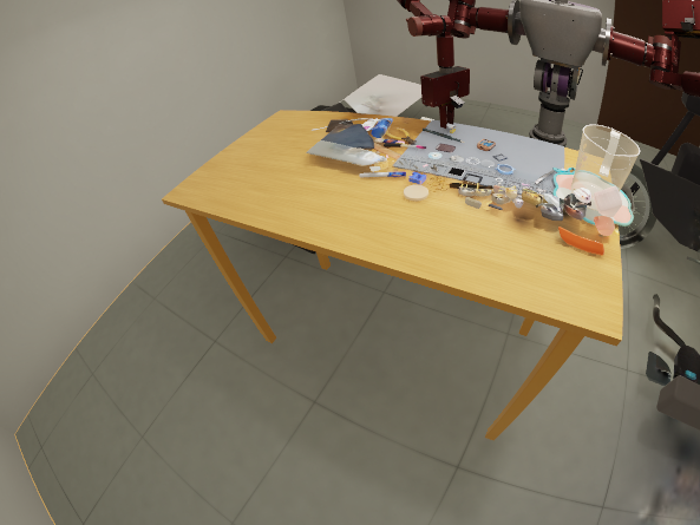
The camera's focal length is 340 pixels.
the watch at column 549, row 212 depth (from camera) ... 57.1 centimetres.
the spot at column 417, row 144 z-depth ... 88.0 centimetres.
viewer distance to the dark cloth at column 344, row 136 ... 92.4 centimetres.
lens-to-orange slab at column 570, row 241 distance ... 54.6 centimetres.
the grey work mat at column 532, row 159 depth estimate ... 76.5 centimetres.
